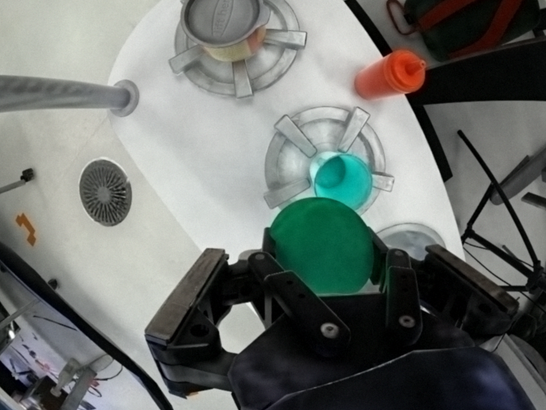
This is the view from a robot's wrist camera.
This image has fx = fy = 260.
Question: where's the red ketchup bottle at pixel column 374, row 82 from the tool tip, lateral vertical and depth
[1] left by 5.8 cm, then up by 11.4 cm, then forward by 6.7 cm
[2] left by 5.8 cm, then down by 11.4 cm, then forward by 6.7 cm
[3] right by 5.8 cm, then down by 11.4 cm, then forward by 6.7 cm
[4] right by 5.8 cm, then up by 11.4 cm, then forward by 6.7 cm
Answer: [4]

